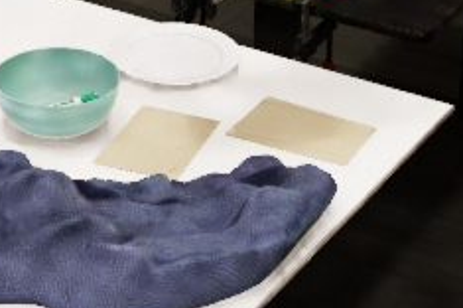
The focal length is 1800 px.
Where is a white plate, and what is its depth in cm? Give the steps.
Position in the image: (140, 50)
Opposite edges: (108, 54), (240, 54)
Apparent size = 240 - 108 = 132 px
Actual size ≈ 18.8 cm
Distance from the camera = focal length · actual size / apparent size = 1800 · 18.8 / 132 = 256.4 cm
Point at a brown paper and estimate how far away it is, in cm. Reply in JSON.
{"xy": [172, 147], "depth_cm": 235.9}
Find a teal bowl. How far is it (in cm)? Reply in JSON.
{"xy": [30, 70], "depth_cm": 246.2}
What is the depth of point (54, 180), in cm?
208.0
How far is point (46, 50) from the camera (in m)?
2.461
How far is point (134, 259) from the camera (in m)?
2.024
